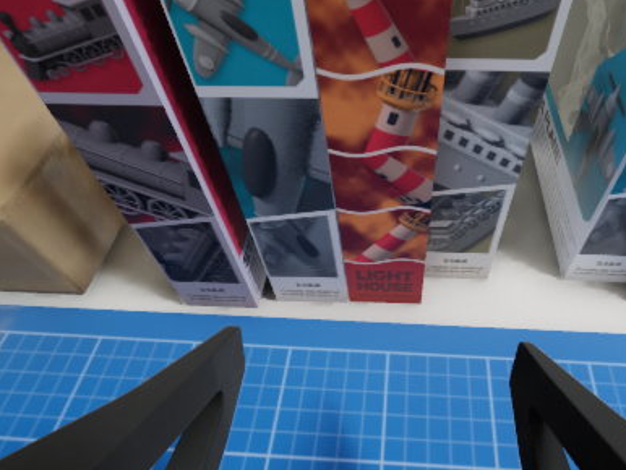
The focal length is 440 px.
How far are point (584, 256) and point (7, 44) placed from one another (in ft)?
0.818

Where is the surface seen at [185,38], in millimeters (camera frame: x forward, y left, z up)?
(136, 35, 58)

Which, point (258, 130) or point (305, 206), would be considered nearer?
point (258, 130)

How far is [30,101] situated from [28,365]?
0.142 metres

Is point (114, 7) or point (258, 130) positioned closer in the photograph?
point (114, 7)

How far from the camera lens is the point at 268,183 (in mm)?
180

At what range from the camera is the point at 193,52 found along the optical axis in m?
0.139

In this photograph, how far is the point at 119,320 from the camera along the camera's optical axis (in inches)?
10.17

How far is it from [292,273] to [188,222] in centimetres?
5.7

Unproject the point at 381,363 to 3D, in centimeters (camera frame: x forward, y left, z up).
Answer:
(21.8, -3.6, -6.4)

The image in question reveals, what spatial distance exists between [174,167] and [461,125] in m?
0.109

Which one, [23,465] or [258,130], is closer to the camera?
[23,465]

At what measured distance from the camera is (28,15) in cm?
13.5

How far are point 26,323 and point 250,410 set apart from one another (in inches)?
5.34

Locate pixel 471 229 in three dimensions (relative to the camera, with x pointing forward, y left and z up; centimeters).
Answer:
(20.9, -7.9, 0.3)

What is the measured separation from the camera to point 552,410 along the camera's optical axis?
8.0 centimetres

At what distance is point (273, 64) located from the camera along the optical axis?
0.451 feet

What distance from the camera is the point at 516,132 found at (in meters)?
0.160

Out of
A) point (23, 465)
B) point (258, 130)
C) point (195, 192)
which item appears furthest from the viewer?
point (195, 192)

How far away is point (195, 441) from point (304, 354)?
133 millimetres

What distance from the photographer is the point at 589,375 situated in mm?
196

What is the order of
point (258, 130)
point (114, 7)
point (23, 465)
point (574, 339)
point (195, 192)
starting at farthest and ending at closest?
point (574, 339) → point (195, 192) → point (258, 130) → point (114, 7) → point (23, 465)

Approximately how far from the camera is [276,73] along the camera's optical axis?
140 mm
